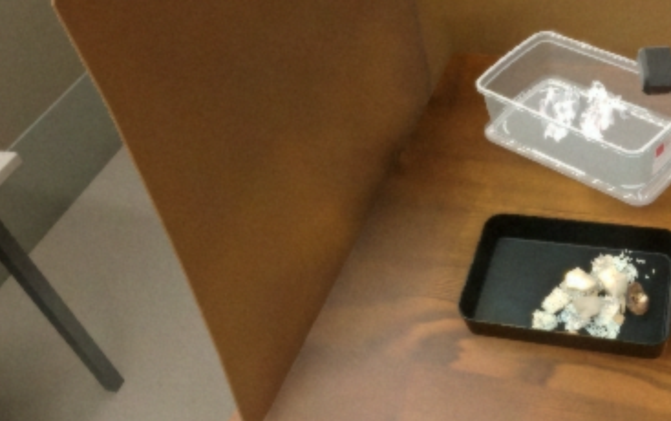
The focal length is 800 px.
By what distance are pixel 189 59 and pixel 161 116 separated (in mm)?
68

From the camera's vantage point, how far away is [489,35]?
1440mm

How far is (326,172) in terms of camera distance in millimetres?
1111

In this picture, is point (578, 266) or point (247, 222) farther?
point (578, 266)

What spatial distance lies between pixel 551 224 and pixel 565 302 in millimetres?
124

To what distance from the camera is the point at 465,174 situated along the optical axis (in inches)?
49.62

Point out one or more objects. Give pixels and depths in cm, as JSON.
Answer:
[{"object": "white crumpled napkin", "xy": [600, 118], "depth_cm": 122.4}, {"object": "black bin", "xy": [521, 259], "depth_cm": 110.6}]

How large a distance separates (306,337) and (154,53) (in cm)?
48.3

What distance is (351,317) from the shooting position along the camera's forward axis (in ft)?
3.688

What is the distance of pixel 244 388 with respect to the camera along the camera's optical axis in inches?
39.37

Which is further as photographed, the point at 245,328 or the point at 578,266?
the point at 578,266

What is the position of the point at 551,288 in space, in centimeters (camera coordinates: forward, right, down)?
(105.8, 29.0, 10.6)

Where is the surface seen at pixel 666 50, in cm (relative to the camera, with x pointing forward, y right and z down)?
(92.5, 40.7, -19.7)

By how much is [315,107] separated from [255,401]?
0.375 meters

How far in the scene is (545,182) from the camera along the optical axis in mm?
1201

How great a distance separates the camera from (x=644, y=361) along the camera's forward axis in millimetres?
947

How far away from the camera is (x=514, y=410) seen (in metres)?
0.955
